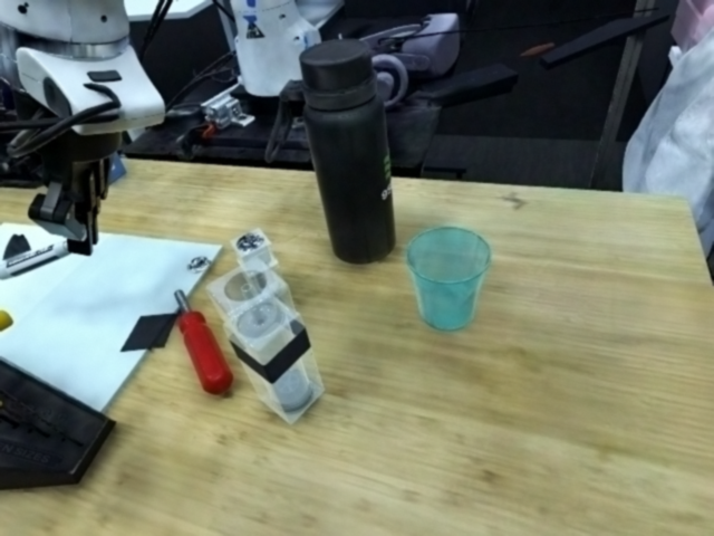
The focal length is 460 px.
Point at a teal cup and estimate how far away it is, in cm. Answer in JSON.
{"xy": [447, 269], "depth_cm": 47.9}
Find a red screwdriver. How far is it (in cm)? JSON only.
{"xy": [209, 369], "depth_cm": 42.7}
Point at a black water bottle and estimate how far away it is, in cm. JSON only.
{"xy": [363, 212], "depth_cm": 49.3}
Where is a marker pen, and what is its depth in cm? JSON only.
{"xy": [9, 267], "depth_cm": 48.4}
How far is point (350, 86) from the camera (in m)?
0.409
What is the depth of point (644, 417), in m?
0.372
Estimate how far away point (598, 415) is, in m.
0.377
